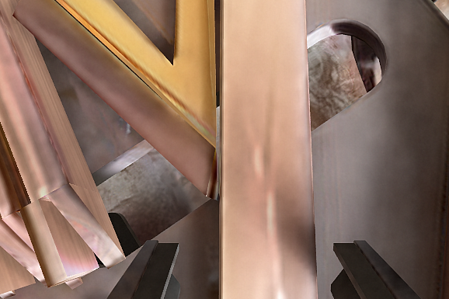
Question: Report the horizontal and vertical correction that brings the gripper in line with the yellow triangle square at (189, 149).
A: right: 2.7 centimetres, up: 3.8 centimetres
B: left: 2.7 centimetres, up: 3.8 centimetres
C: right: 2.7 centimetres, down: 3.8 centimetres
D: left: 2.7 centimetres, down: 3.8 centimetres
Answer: B

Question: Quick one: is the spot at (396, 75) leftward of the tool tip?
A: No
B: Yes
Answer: A

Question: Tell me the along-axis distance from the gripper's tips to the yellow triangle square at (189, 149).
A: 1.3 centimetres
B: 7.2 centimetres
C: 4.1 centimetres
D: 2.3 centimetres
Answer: D

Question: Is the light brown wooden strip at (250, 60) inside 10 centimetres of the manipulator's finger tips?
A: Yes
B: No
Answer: A

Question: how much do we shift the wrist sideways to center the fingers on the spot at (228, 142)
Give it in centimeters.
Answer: Left: 1.0 centimetres

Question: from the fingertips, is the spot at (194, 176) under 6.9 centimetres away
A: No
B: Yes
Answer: B

